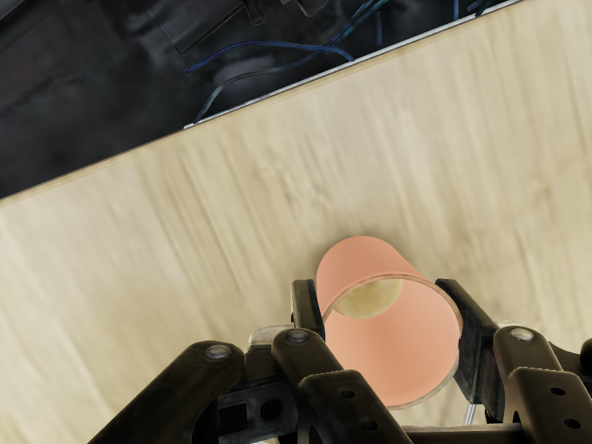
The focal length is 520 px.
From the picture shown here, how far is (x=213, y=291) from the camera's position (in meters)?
0.20

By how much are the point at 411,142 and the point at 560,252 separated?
7.3 centimetres

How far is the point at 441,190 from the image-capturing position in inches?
7.54

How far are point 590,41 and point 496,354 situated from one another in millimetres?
123

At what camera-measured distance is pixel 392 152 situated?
0.19 m

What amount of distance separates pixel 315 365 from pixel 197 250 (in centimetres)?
9.7

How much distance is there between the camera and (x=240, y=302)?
201mm

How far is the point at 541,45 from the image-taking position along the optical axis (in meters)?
0.18

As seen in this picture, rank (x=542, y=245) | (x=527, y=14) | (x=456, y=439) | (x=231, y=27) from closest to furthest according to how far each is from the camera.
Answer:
(x=456, y=439) < (x=527, y=14) < (x=542, y=245) < (x=231, y=27)

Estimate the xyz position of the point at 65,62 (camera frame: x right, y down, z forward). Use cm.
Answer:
(-38.6, -26.7, 87.2)

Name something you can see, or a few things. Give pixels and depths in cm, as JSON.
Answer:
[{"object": "small orange cup", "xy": [425, 344], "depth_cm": 16.3}]

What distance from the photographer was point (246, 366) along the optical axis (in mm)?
119

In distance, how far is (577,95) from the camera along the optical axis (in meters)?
0.18

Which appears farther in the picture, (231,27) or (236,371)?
(231,27)

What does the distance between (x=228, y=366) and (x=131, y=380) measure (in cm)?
11.6

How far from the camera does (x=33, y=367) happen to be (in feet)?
0.67

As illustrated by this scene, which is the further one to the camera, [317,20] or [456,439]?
[317,20]

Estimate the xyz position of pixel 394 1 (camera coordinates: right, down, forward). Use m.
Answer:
(0.163, -0.365, 0.865)
